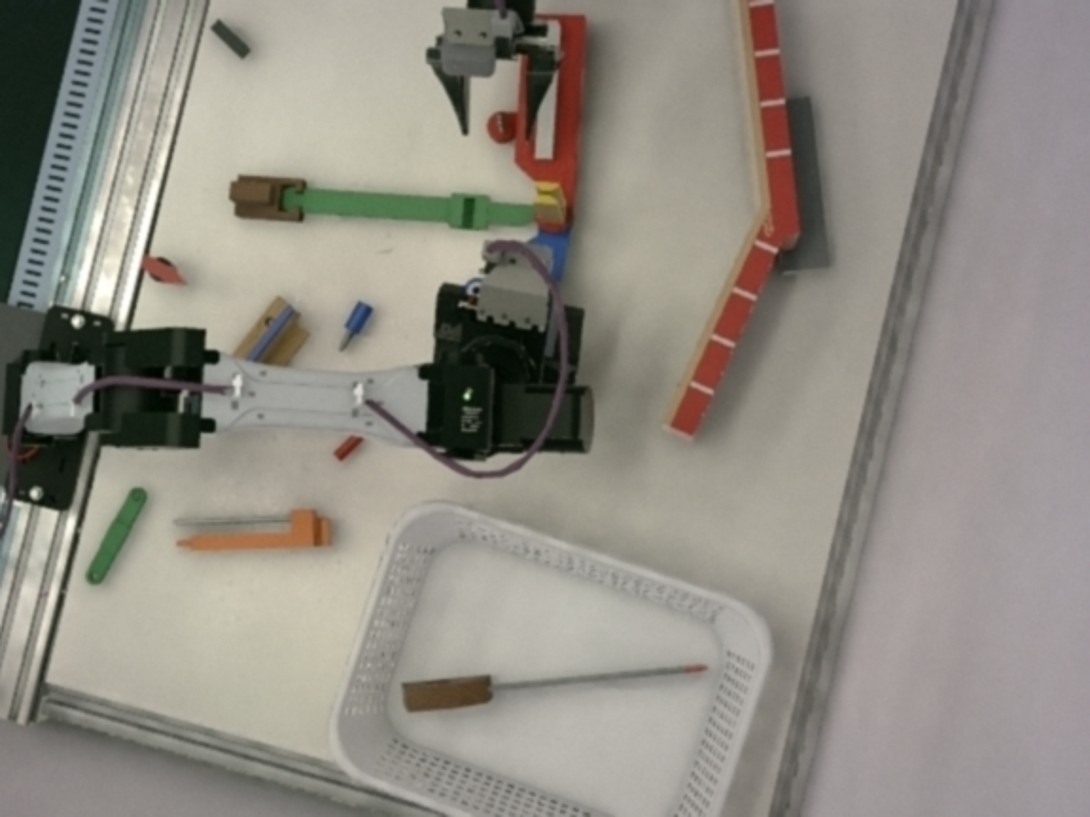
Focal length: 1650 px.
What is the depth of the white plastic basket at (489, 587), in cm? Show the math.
Real span ≈ 35.2 cm
Opposite edges: (357, 627), (741, 755)
Span in pixels = sqrt((741 - 357)^2 + (755 - 627)^2) = 405 px
Depth = focal length * real span / span in pixels = 1650 * 35.2 / 405 = 143.4 cm
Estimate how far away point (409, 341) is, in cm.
159.9
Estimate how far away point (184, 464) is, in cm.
163.2
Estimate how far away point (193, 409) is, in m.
1.239
